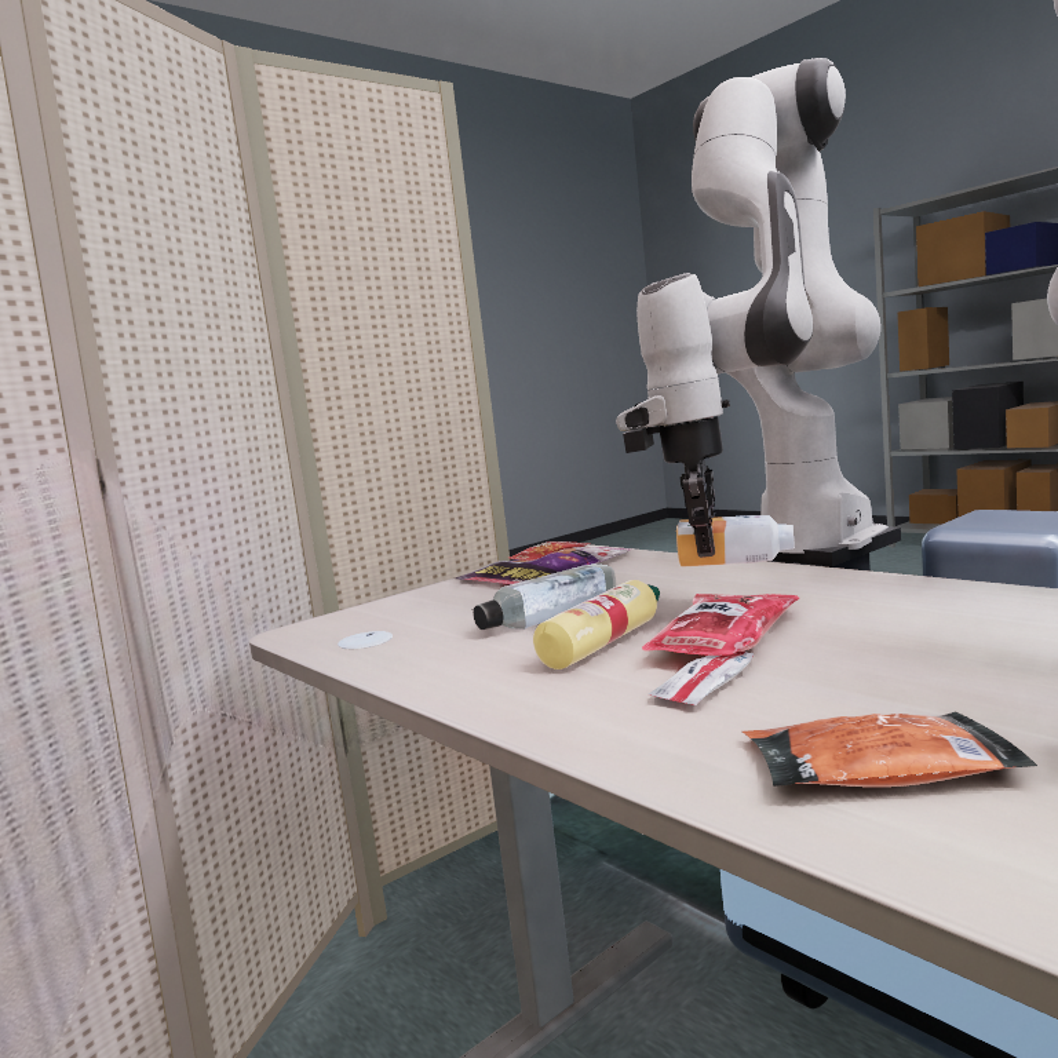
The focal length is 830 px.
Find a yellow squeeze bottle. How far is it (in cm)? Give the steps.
Location: (576, 642)
Edge pixels: (584, 602), (606, 645)
Apparent size = sqrt((606 - 584)^2 + (645 - 602)^2) = 48 px
Physical size ≈ 5.6 cm
Distance = focal length * physical size / apparent size = 830 * 5.6 / 48 = 96.8 cm
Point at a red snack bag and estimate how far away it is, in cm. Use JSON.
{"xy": [745, 620], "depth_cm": 91.2}
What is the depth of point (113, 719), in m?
1.14
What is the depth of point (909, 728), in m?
0.62
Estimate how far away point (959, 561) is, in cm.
125.5
